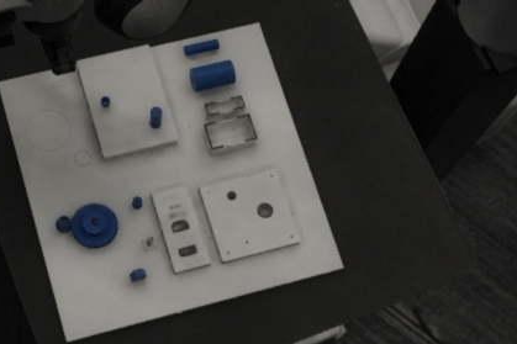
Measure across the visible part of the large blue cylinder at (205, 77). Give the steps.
Real span ≈ 6.3 cm
Edge pixels: (190, 81), (234, 71)
Apparent span = √((234 − 190)² + (81 − 71)²) = 45 px
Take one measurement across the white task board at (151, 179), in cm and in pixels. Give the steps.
Real span ≈ 38.3 cm
Edge pixels: (32, 212), (299, 140)
Apparent span = √((299 − 32)² + (212 − 140)²) = 277 px
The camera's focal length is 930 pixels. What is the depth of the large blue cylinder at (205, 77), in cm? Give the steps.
Distance = focal length × real span ÷ apparent span = 930 × 6.3 ÷ 45 = 130.2 cm
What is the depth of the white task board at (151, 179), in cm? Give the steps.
Distance = focal length × real span ÷ apparent span = 930 × 38.3 ÷ 277 = 128.6 cm
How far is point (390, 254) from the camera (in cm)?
127.6
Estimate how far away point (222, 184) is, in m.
1.270
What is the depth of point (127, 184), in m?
1.270
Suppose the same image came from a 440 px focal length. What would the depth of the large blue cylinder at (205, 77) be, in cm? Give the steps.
Distance = focal length × real span ÷ apparent span = 440 × 6.3 ÷ 45 = 61.6 cm
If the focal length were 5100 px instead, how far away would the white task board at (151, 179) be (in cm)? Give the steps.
Distance = focal length × real span ÷ apparent span = 5100 × 38.3 ÷ 277 = 705.2 cm
